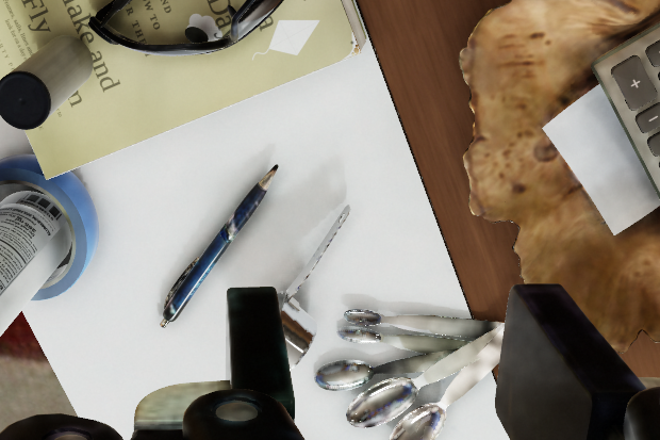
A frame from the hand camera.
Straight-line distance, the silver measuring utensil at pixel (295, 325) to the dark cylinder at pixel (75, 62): 21.1 cm.
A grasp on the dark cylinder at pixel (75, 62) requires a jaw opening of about 3.0 cm.
